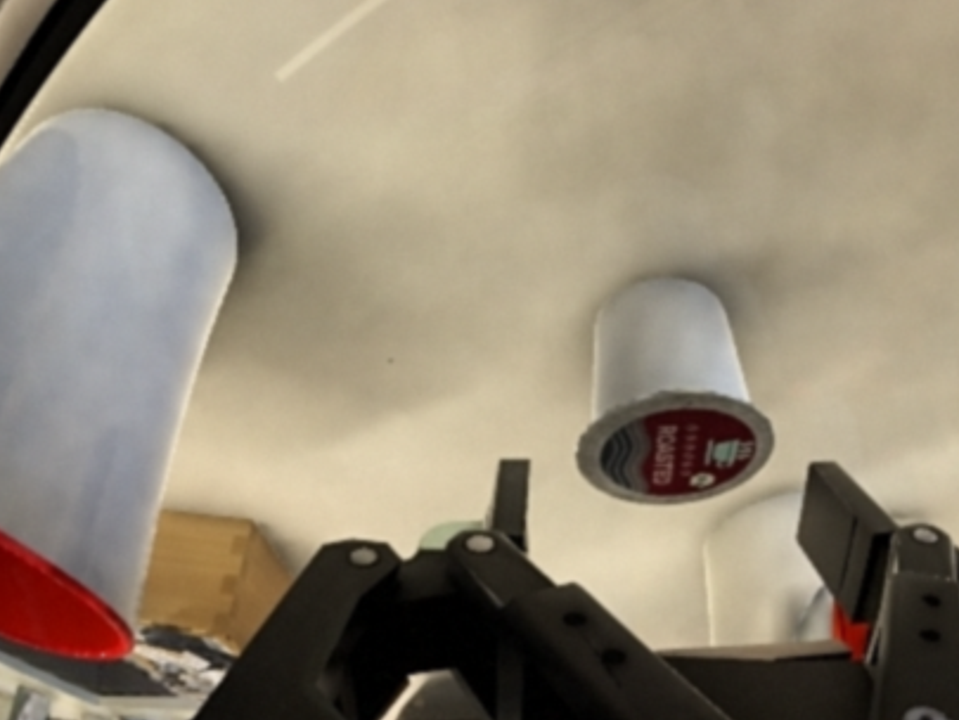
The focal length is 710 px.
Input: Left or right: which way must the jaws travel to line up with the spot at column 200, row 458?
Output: left
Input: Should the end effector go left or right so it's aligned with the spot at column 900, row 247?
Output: right
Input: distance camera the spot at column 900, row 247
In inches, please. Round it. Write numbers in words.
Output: seven inches
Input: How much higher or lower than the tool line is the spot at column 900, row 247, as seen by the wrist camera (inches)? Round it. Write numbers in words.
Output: up by two inches
